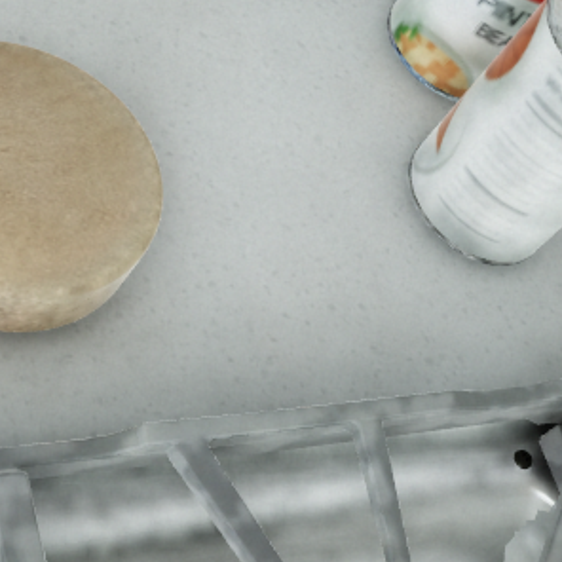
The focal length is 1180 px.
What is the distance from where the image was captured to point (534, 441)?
0.497m

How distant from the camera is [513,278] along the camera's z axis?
55.0 cm

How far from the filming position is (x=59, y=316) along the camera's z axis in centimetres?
42.5

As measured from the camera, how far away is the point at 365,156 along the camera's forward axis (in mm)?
551

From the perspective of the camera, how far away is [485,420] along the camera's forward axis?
0.465 m

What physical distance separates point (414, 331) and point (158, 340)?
0.118 m

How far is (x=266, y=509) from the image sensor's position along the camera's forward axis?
43.0cm

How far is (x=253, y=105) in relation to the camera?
53.8 cm

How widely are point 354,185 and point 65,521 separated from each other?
21.9 cm

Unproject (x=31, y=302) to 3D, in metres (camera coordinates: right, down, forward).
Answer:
(-0.087, 0.008, 0.408)

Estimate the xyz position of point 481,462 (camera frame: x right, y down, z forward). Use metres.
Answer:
(0.080, 0.073, 0.480)

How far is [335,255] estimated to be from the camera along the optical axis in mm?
513
